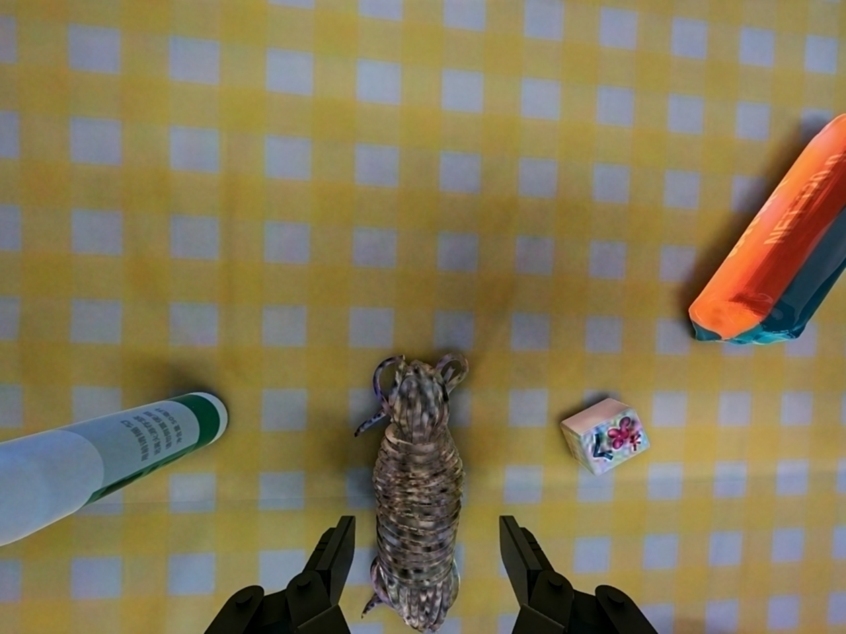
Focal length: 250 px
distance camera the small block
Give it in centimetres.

16.1

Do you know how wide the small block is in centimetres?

4.7

